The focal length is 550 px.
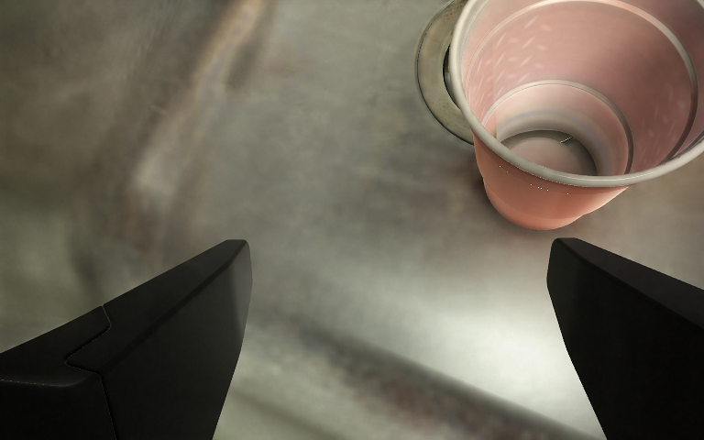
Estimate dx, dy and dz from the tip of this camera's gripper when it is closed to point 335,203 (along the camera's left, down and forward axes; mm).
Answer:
(19, -18, 211)

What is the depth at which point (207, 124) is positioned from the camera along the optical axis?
34.8 cm

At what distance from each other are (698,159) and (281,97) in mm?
236

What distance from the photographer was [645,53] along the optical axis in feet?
0.75

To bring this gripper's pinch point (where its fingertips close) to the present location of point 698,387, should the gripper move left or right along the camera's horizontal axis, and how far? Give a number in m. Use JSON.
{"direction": "right", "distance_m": 0.032}

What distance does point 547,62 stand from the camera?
26.1cm

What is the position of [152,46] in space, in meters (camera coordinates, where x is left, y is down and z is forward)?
(0.118, -0.103, 0.328)

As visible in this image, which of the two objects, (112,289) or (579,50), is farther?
(112,289)

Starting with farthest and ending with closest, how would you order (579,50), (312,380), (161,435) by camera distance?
(312,380) → (579,50) → (161,435)

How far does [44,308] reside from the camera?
24.3cm

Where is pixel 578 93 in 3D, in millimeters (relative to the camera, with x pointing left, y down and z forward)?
(-112, -62, 274)

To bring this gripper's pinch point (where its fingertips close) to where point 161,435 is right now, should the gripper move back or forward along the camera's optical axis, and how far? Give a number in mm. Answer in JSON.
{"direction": "back", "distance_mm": 38}

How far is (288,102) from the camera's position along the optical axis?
34.3 cm

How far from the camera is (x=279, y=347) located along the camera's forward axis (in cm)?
29.7

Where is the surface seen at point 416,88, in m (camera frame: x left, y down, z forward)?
(-0.038, -0.078, 0.329)

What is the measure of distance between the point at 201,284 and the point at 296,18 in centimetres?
31.2

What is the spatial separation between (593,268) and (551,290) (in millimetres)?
19

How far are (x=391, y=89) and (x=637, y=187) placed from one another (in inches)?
5.76

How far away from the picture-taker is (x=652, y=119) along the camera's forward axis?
0.24m

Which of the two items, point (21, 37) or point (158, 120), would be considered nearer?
point (21, 37)

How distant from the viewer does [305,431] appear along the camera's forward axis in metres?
0.23

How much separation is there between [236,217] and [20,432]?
11.27 inches

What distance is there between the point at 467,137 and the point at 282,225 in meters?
0.12

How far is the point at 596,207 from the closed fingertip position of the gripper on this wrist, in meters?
0.17

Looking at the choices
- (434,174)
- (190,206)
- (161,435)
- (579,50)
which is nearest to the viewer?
(161,435)

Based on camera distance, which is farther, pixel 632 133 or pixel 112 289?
pixel 112 289

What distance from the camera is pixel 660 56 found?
0.22 meters
